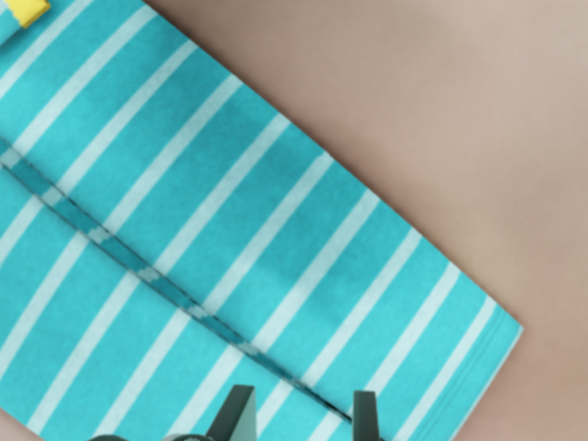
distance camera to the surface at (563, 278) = 10 inches
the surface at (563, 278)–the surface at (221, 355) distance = 7 inches
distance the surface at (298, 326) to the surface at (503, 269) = 4 inches
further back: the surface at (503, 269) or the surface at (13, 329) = The surface at (503, 269)
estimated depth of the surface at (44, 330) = 8 inches
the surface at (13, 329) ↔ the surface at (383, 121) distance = 7 inches
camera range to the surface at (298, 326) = 8 inches
